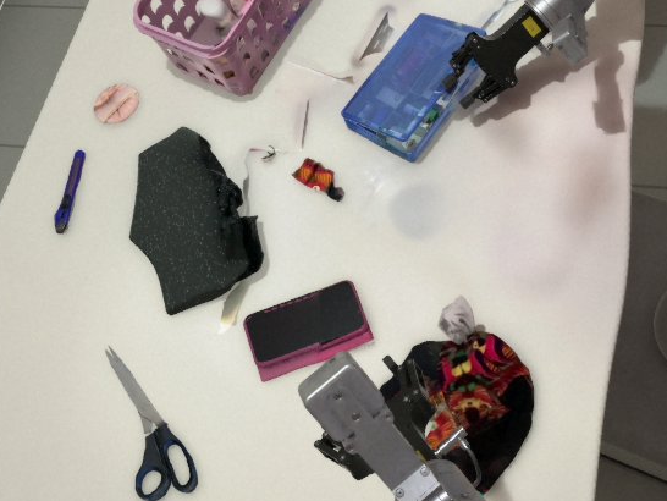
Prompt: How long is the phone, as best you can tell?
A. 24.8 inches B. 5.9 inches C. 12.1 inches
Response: B

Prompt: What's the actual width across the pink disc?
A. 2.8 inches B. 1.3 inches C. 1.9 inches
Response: A

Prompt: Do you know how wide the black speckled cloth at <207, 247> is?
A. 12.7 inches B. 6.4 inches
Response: B

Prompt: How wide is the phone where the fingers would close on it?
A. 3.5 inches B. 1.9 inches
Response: A

